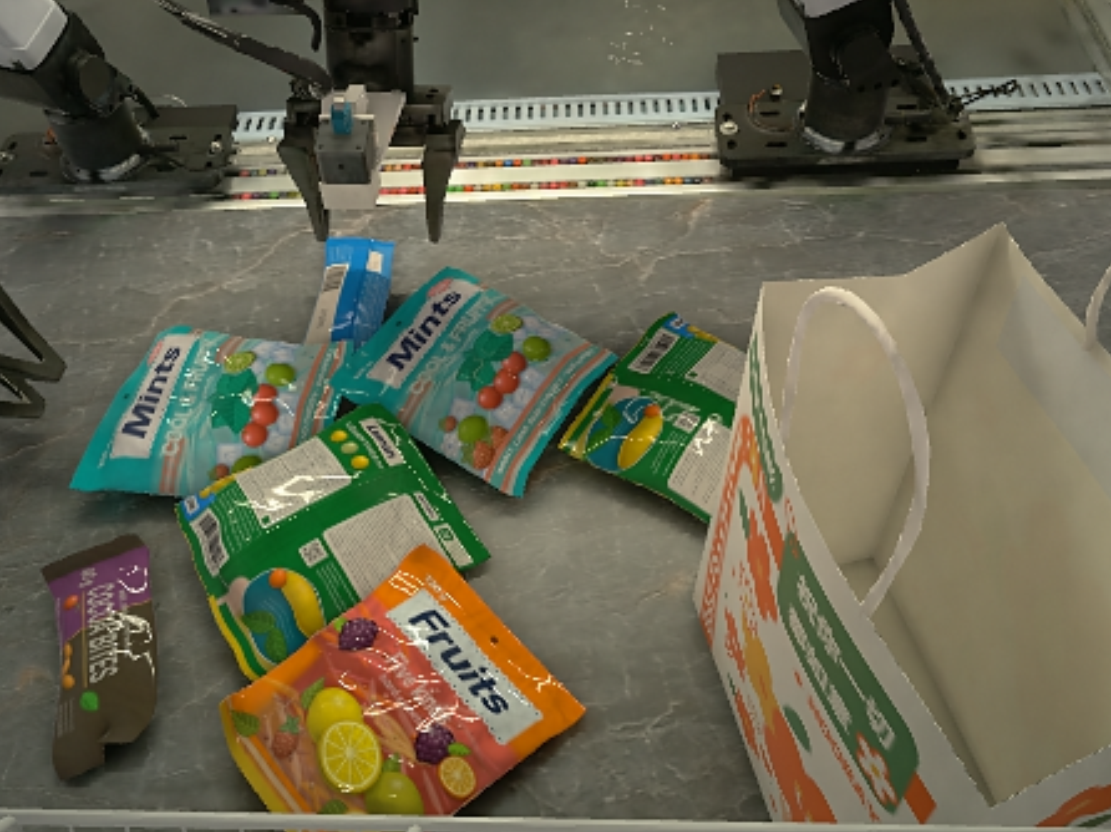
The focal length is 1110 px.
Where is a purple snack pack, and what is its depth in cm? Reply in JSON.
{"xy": [120, 648], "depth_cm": 62.8}
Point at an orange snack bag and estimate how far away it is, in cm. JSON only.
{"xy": [449, 688], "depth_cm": 59.4}
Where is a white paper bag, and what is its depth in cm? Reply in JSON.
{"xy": [927, 638], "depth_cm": 61.0}
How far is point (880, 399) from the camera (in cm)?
52.9
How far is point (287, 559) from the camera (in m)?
0.64
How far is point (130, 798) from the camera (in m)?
0.59
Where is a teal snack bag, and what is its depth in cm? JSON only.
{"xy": [165, 427], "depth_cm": 71.3}
